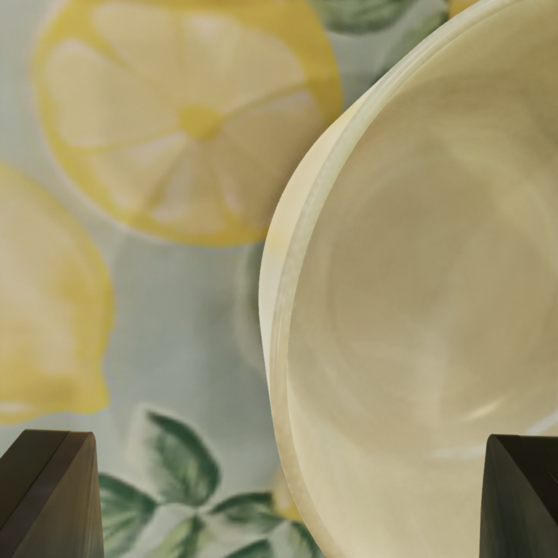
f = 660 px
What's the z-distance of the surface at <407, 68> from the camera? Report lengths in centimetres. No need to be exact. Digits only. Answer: 11
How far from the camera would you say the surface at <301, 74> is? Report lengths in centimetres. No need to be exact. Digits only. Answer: 17
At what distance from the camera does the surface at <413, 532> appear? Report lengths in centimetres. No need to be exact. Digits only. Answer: 17
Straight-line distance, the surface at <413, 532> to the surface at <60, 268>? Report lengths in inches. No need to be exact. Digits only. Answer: 4
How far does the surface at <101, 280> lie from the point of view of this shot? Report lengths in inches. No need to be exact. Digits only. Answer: 7
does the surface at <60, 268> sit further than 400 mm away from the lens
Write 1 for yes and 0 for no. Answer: 0
